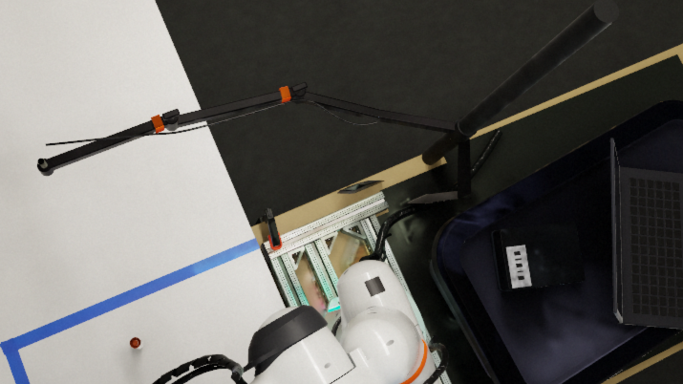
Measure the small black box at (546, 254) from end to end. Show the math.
Real span ≈ 16.3 cm
Edges: (493, 261), (580, 250)
Apparent span = √((580 - 493)² + (261 - 250)²) = 88 px
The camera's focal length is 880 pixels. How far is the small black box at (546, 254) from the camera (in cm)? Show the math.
Distance from the camera = focal length × real span / apparent span = 880 × 16.3 / 88 = 163.0 cm
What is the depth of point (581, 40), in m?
1.188
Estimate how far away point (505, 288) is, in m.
1.613
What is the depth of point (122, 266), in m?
1.726
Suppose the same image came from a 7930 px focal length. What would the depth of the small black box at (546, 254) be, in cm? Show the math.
Distance from the camera = focal length × real span / apparent span = 7930 × 16.3 / 88 = 1468.9 cm
